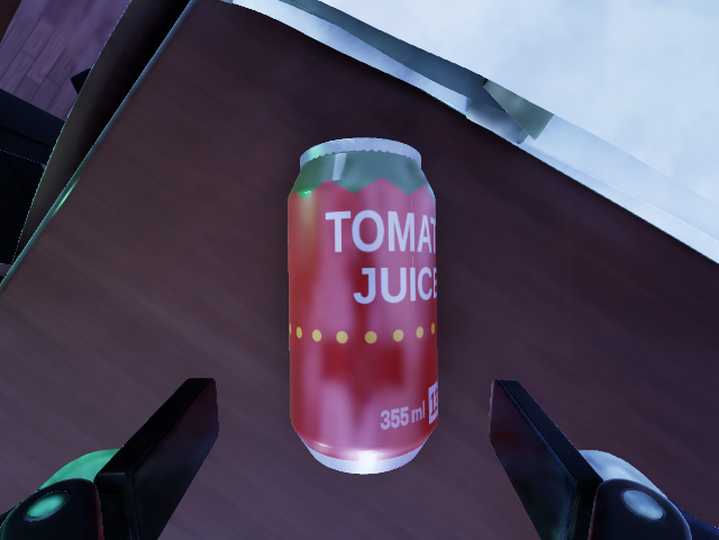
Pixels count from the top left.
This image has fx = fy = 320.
Measure the red juice can @ column 357, row 341 to the point at column 407, row 194, straight line. No need to be exact.

2 inches

The point at column 63, row 399 from the point at column 628, row 186, distance? No need to be exact.

13 inches

Tell me if the point at column 407, row 194 is beyond 7 inches from the camera. Reply YES or NO.

NO

Can you tell me which is farther away, the red juice can @ column 357, row 341 or the point at column 71, row 223?

the point at column 71, row 223

Which lies at the greater depth: the point at column 63, row 399 or the point at column 663, row 37?

the point at column 63, row 399

